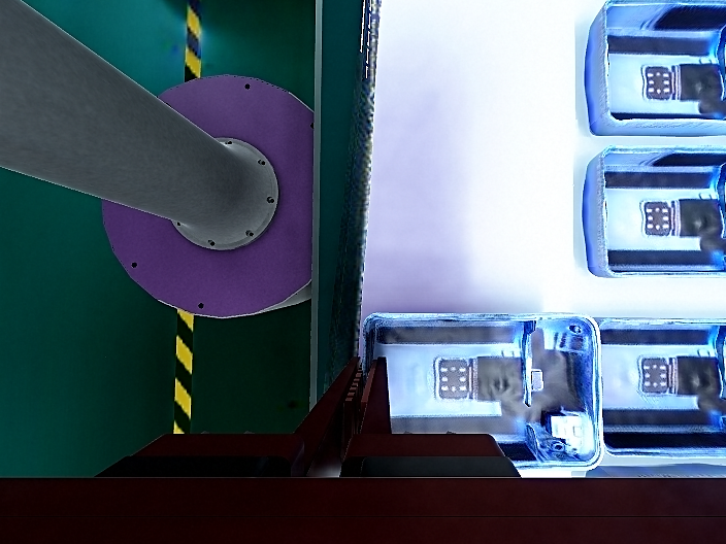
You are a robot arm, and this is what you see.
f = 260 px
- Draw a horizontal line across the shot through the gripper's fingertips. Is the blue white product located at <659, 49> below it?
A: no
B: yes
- A: no
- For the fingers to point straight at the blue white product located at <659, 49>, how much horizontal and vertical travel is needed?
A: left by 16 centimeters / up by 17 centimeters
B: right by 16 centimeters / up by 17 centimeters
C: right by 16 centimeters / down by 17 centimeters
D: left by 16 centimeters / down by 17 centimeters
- B: right by 16 centimeters / up by 17 centimeters
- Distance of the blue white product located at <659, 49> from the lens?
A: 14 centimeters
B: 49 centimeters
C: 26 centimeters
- A: 14 centimeters
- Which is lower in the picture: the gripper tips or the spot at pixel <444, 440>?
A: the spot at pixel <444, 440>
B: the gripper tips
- A: the spot at pixel <444, 440>
